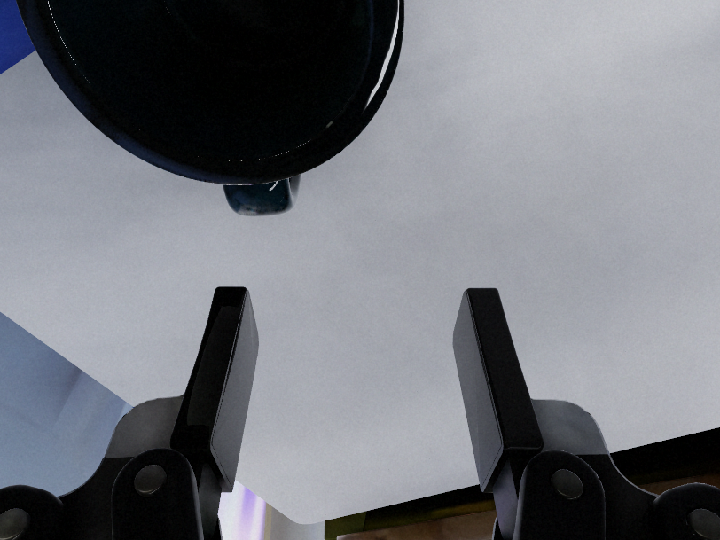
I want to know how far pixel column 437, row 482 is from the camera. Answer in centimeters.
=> 49.8 centimeters.
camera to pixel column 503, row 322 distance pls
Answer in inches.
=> 4.0 inches.
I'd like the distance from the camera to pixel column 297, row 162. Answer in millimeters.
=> 160 millimeters.
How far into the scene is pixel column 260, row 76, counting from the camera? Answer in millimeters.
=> 215 millimeters.
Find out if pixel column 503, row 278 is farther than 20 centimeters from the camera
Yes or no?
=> Yes.
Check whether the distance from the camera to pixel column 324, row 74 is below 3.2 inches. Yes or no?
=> No.
